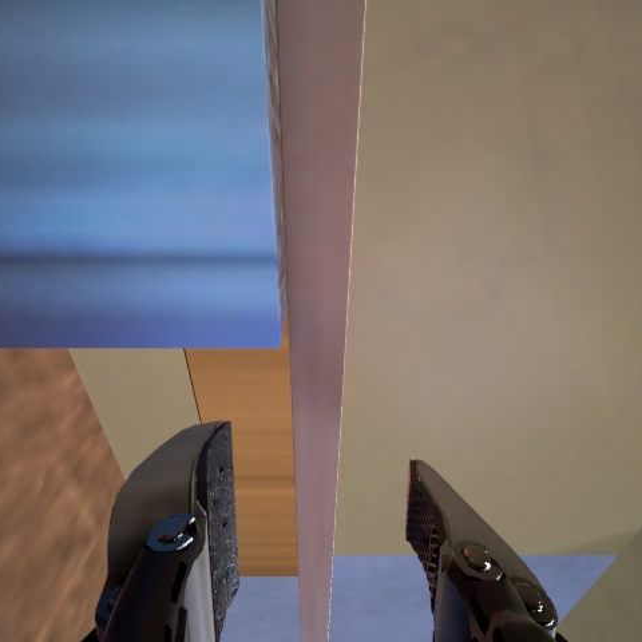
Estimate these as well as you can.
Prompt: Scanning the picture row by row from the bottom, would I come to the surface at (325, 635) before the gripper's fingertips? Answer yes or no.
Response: yes

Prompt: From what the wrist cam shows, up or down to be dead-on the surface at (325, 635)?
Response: down

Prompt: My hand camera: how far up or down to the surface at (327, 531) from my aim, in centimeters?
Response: down: 5.5 cm

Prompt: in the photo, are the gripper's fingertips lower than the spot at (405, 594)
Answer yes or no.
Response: no

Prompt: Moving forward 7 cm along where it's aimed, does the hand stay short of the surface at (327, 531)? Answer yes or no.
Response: no

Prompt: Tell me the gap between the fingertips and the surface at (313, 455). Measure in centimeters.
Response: 1.2 cm

